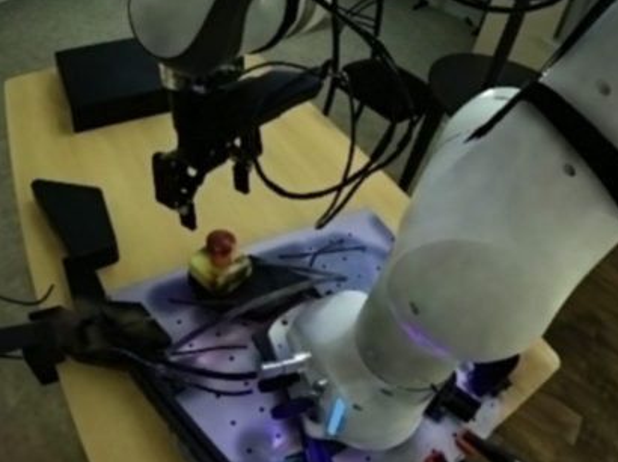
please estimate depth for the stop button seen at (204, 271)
Roughly 612 millimetres.

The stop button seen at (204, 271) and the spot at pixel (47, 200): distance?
Roughly 303 millimetres.

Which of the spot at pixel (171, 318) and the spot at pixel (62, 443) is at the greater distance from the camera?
The spot at pixel (62, 443).

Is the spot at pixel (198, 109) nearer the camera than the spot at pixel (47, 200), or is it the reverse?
The spot at pixel (198, 109).

